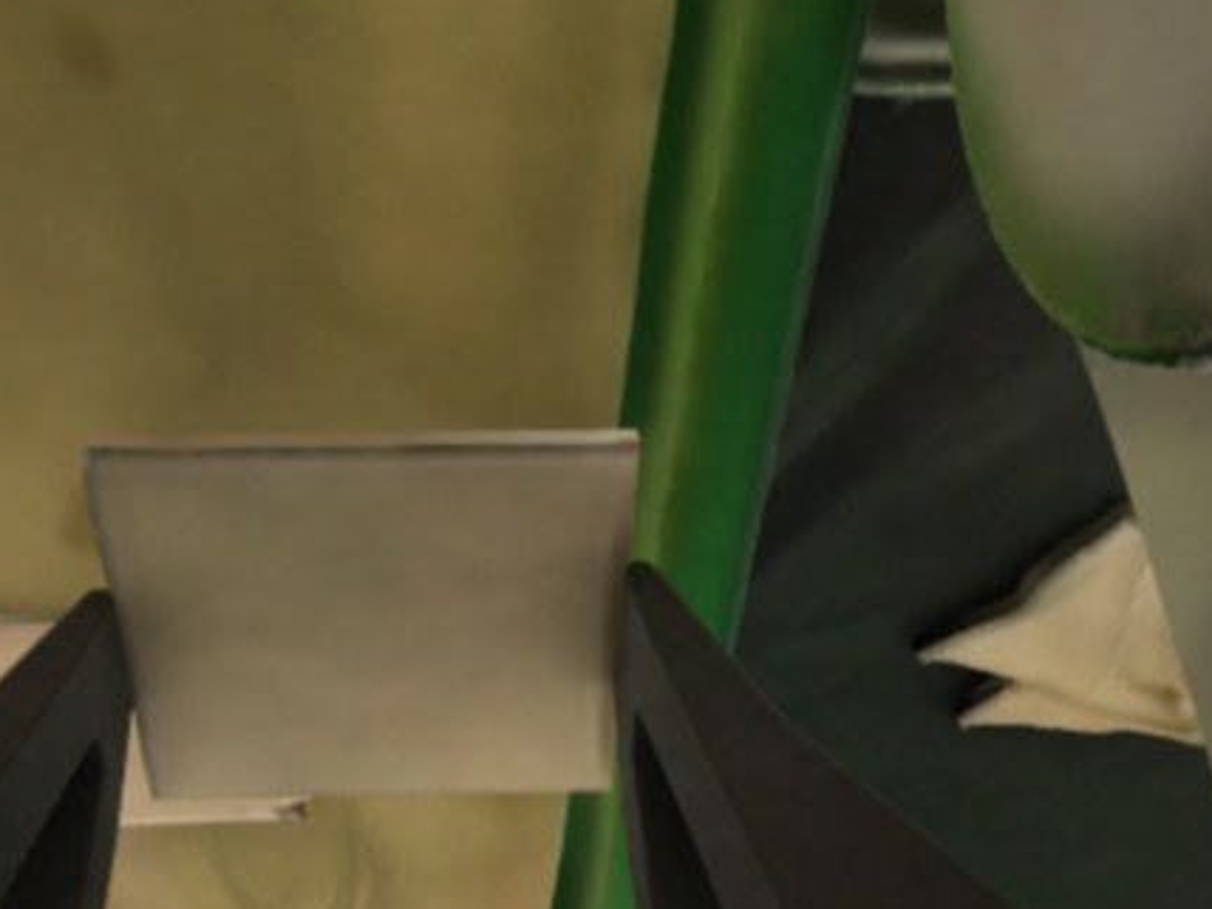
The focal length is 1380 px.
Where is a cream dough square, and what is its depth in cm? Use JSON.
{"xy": [474, 613], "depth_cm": 13.9}
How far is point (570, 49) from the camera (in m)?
0.14
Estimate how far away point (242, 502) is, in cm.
13.0
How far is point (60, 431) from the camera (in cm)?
18.7
